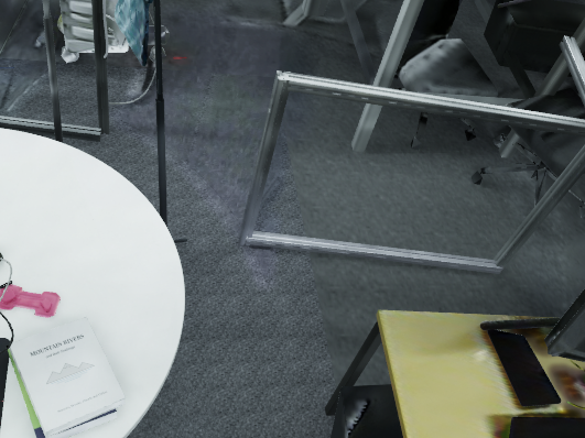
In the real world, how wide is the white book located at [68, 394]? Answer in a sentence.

I'd put it at 0.18 meters.

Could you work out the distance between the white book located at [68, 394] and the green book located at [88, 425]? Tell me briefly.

Around 0.09 meters.

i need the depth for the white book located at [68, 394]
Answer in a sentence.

It's roughly 1.46 meters from the lens.

